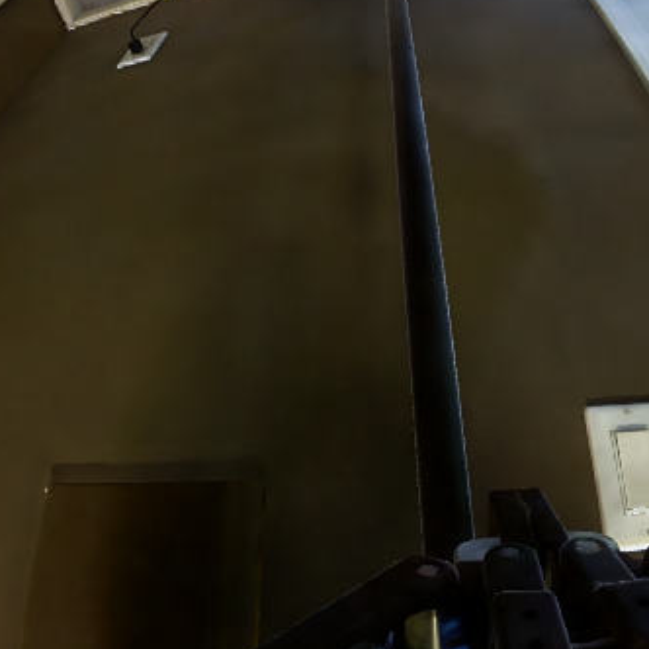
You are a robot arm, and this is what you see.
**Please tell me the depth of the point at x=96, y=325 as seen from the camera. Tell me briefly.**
Approximately 0.567 m.

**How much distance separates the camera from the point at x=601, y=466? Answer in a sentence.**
It's roughly 0.369 m from the lens.

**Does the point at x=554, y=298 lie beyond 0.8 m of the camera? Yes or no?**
no

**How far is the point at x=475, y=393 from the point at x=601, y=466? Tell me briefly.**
0.111 m

